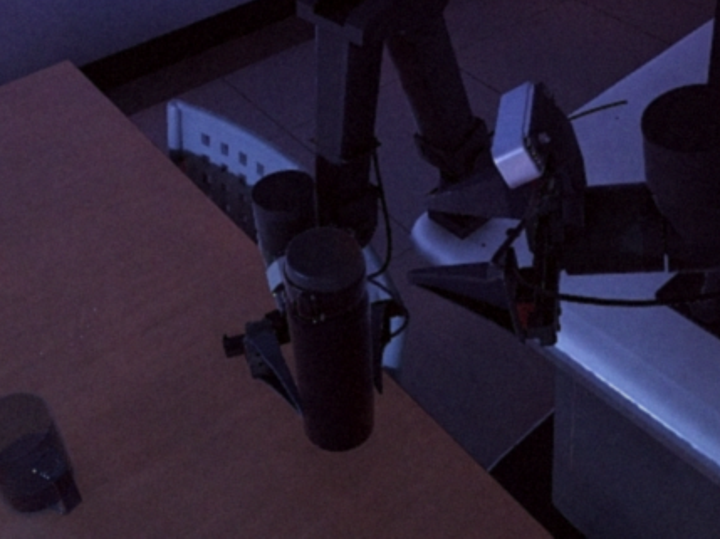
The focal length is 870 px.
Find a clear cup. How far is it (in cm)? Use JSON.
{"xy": [19, 445], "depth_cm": 84.0}
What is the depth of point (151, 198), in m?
1.16
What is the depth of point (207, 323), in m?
0.99
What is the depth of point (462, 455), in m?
0.85
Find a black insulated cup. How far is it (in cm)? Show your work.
Pixel: (334, 423)
Opposite edges: (290, 342), (370, 333)
Size in pixels = sqrt((370 - 290)^2 + (342 - 333)^2) = 81 px
Physical size ≈ 6.4 cm
Depth = focal length * physical size / size in pixels = 870 * 6.4 / 81 = 68.7 cm
